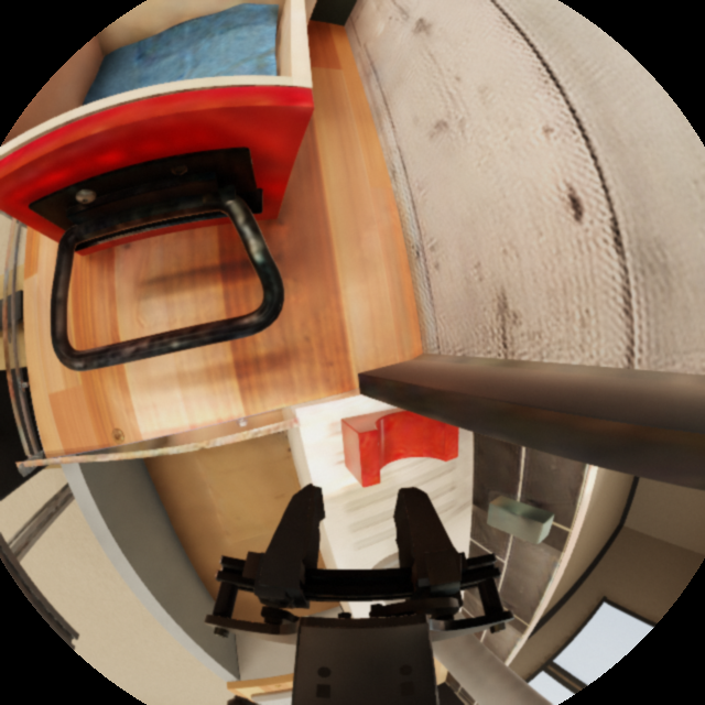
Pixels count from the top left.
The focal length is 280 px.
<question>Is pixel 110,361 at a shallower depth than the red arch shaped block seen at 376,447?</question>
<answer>yes</answer>
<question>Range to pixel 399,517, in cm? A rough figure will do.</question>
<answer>10</answer>
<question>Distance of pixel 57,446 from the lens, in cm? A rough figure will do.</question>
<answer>9</answer>
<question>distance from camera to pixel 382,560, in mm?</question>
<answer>168</answer>
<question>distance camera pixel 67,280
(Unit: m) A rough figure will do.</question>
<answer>0.07</answer>
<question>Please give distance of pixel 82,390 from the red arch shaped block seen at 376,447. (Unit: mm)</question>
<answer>162</answer>
